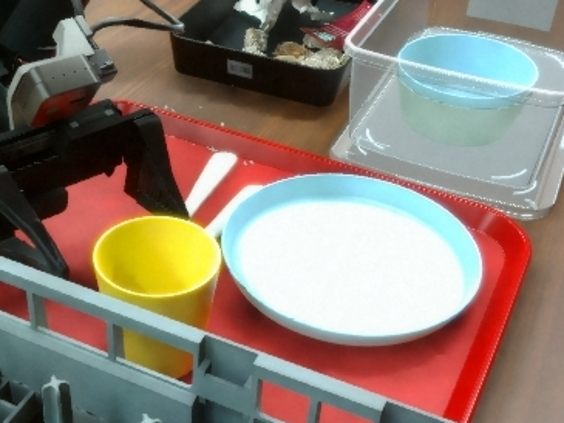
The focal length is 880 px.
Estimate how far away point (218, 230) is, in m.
0.665
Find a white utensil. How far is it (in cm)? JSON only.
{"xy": [212, 178], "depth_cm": 73.4}
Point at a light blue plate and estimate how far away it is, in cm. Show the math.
Position in the image: (288, 252)
Edge pixels: (224, 260), (482, 260)
Span in the image = 482 - 224 = 258 px
Physical span ≈ 18.5 cm
Depth = focal length · physical span / span in the image = 880 · 18.5 / 258 = 63.1 cm
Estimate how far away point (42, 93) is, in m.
0.518
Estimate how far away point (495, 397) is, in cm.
55.9
